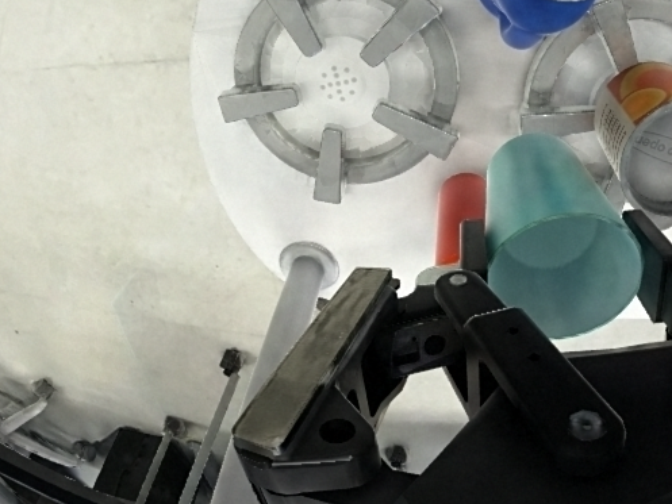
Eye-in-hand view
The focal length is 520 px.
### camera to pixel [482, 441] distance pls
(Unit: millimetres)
That's 80 millimetres.

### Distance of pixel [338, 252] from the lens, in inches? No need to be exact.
I'd say 14 inches.

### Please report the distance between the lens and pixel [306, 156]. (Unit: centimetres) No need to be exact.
31 centimetres from the camera.

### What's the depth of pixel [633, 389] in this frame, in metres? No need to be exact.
Around 0.08 metres.

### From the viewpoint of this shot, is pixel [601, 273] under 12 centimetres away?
No

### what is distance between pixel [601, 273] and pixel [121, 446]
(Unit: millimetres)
Roughly 1741 millimetres in a straight line.

